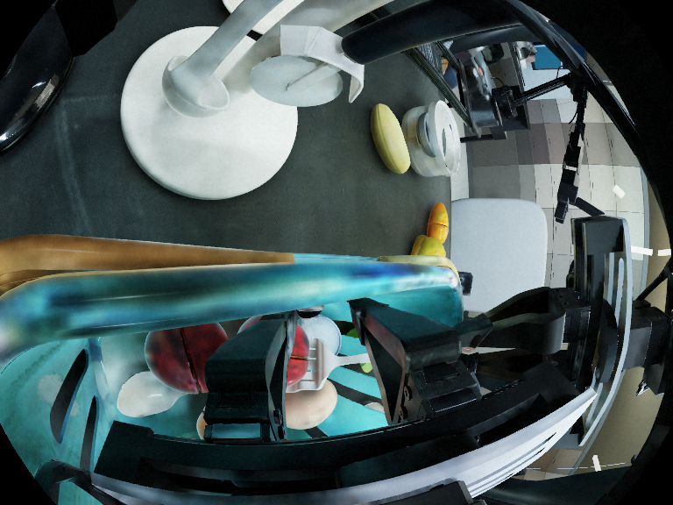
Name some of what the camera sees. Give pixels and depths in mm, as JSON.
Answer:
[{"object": "toy kitchen utensil", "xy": [305, 80], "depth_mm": 81}, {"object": "toy ladle", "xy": [195, 85], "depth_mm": 79}, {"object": "red toy fruit", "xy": [174, 362], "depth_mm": 102}, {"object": "white pot", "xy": [432, 124], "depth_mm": 295}]

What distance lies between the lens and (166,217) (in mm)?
139

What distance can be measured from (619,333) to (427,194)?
0.365 m

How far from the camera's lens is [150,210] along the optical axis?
13.0cm

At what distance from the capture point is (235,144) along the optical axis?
0.508 ft

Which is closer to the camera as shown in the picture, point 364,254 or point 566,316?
point 566,316

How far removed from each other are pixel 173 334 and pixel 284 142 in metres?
0.154

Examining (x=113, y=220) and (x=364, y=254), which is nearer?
(x=113, y=220)

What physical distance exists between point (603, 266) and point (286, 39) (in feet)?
0.535

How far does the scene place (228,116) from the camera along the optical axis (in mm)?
148

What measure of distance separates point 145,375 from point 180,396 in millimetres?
30

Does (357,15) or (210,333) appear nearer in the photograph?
(357,15)

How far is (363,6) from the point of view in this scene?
0.207 ft

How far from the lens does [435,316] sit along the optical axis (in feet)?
0.554

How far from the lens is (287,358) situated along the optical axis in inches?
4.91

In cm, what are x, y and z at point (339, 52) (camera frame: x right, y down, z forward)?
(0.1, -6.5, 6.7)

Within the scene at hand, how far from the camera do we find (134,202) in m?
0.122

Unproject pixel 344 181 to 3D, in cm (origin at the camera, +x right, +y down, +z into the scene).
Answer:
(0.8, -7.3, 25.7)
